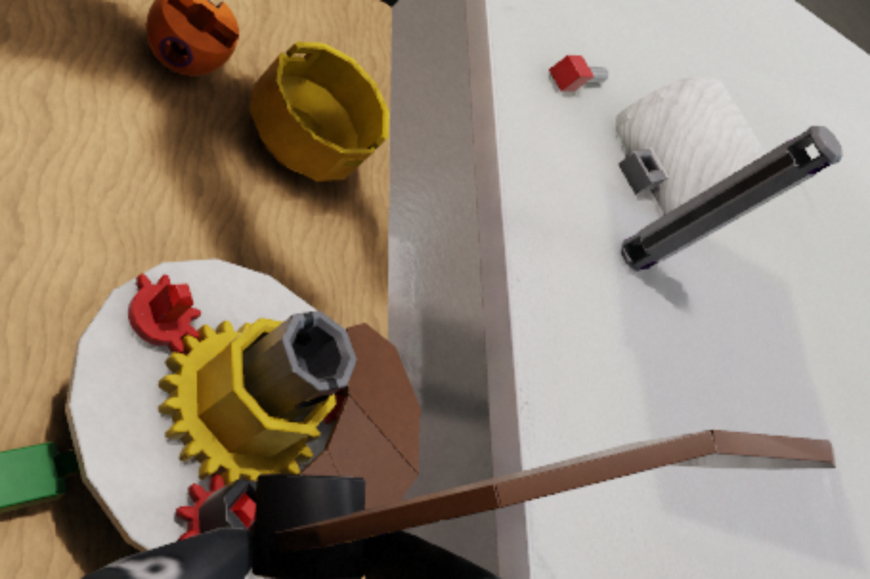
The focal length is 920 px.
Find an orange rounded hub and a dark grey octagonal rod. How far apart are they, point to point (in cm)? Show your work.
Orange rounded hub: pixel (178, 46), depth ≈ 47.2 cm
Dark grey octagonal rod: pixel (696, 220), depth ≈ 43.8 cm
Gap across the image ≈ 26.7 cm
Depth gap = 47.2 − 43.8 = 3.4 cm
Straight-line distance = √(gap across the image² + depth gap²) = √(26.7² + 3.4²) = 26.9 cm
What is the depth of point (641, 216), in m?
0.50
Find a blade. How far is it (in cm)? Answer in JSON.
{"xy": [293, 536], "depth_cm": 15.4}
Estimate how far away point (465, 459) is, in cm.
138.3
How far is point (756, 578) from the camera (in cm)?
40.9
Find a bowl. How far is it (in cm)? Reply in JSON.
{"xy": [312, 119], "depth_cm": 52.3}
